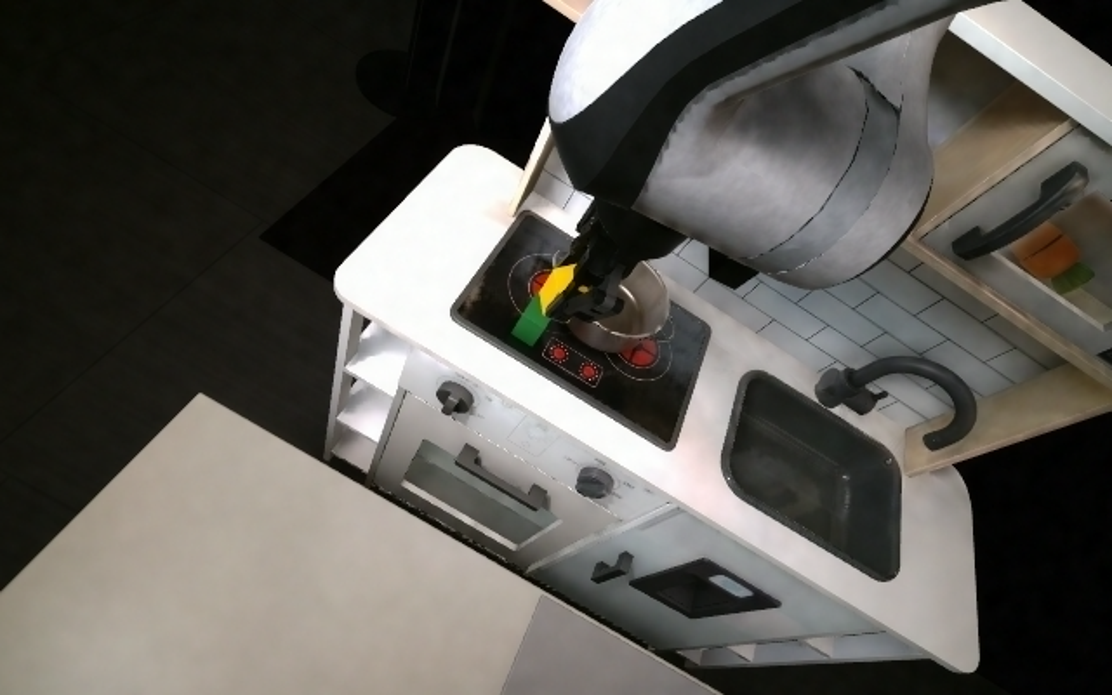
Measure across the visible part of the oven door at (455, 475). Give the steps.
True size ≈ 29.6 cm
Opposite edges: (389, 436), (570, 543)
Apparent size = √((570 − 389)² + (543 − 436)²) = 210 px
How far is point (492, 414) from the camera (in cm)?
62.9
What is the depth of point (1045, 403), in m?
0.603
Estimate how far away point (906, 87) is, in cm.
24.7
